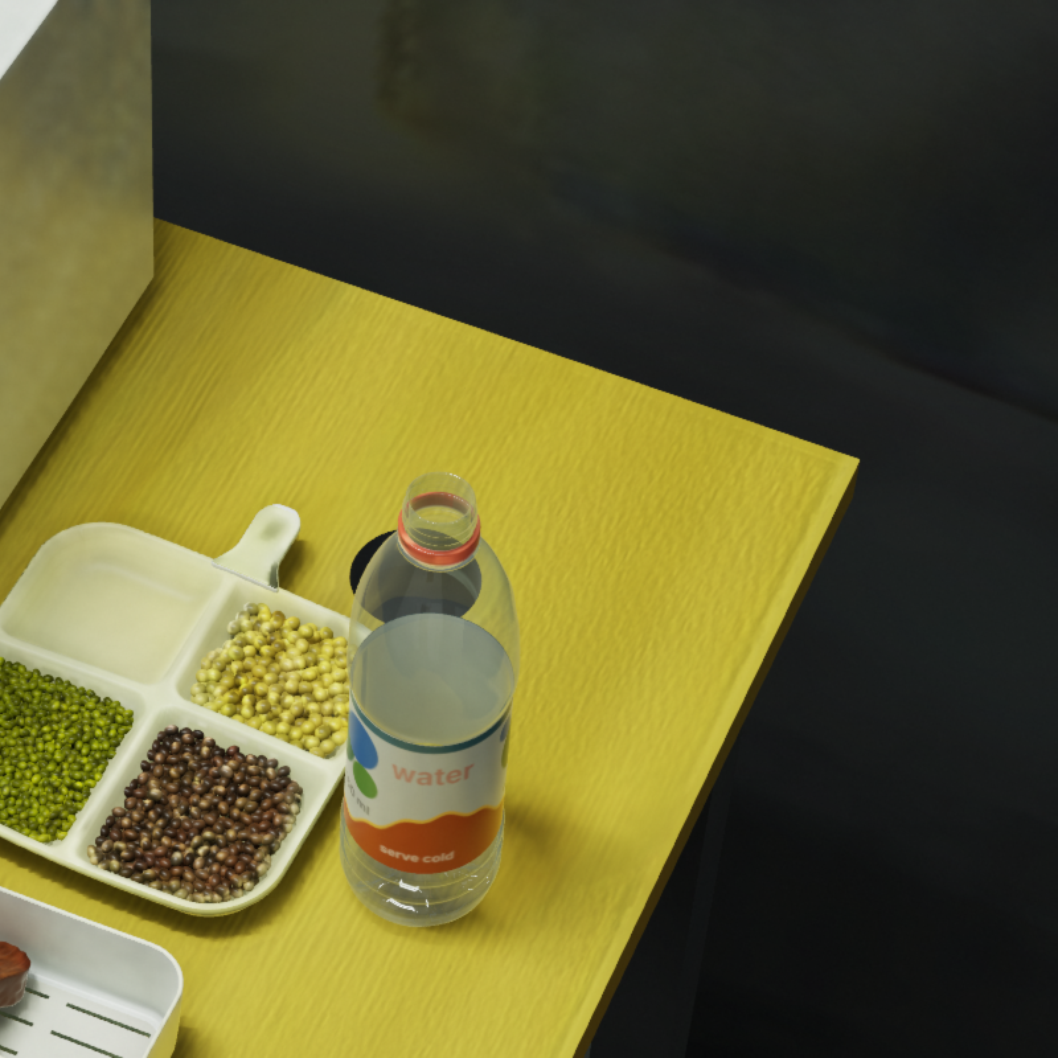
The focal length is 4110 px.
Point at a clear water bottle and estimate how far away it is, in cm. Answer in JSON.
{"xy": [405, 821], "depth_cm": 156.3}
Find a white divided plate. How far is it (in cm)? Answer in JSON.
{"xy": [106, 591], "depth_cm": 172.1}
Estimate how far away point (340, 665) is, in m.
1.688
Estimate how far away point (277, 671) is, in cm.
168.3
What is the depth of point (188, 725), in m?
1.664
